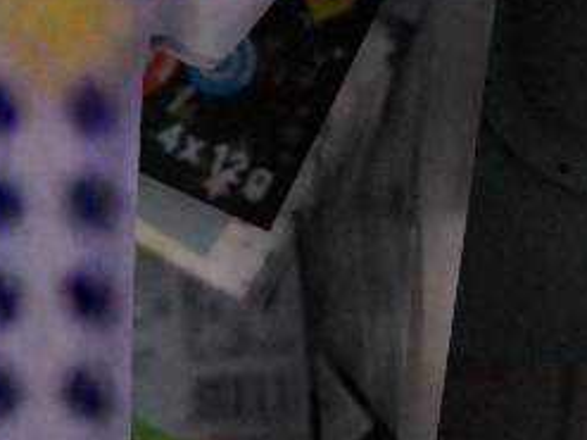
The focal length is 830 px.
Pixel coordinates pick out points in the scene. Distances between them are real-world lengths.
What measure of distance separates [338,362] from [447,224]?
0.185ft

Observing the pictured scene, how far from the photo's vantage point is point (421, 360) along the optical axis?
0.253m

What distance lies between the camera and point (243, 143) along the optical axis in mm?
217

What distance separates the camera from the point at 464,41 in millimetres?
259

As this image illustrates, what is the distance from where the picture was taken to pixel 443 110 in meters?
0.257

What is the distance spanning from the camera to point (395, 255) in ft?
0.791

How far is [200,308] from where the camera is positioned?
0.212 metres

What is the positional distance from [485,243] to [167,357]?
0.507 m

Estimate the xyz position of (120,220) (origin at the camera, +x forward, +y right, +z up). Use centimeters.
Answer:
(9.9, -2.1, 0.0)

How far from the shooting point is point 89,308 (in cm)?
9.8

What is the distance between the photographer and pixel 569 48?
62.0 cm

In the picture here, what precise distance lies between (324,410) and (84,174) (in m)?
0.141

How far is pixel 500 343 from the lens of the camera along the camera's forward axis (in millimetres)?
683

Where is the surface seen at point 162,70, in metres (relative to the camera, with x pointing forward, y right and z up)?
(0.213, -0.034, 0.039)

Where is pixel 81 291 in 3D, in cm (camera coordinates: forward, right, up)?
(9.8, -2.6, -0.9)
